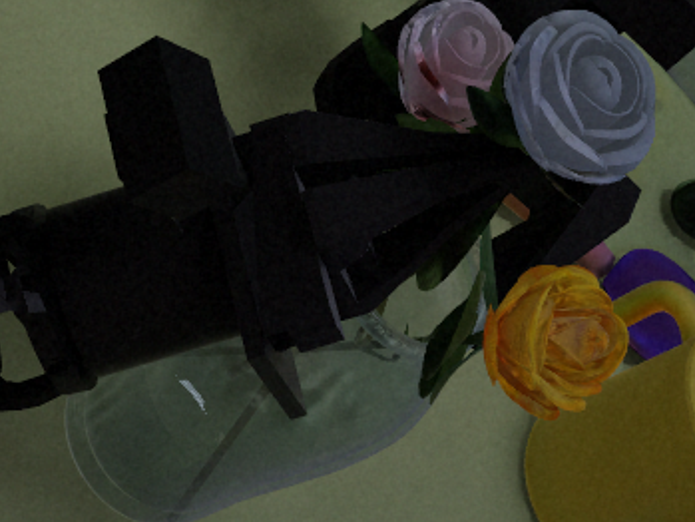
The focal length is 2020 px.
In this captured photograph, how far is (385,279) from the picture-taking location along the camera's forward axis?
65.2 cm

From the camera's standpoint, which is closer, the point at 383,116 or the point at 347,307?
the point at 347,307

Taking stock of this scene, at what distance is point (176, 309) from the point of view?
0.626m

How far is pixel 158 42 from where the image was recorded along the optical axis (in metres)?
0.560

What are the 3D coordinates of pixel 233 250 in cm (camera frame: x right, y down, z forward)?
(-3.4, -0.3, 61.3)

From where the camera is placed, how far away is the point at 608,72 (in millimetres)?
602

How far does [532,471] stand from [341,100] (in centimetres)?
29.3

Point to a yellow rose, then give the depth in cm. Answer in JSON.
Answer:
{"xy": [550, 341], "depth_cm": 66.2}

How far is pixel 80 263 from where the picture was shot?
625 mm

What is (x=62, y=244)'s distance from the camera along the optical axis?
62.9cm

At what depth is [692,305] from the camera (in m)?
0.971

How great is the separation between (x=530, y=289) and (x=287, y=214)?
0.096m

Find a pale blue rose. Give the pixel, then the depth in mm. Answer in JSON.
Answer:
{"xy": [582, 72], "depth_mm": 594}

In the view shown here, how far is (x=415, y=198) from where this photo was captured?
2.026 ft

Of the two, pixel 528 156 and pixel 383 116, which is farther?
pixel 383 116

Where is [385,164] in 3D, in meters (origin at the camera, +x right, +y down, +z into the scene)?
(0.012, -0.030, 0.629)

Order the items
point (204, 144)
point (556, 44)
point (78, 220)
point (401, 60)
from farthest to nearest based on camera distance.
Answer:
point (401, 60) → point (78, 220) → point (556, 44) → point (204, 144)

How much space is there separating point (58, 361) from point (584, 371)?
0.578 ft
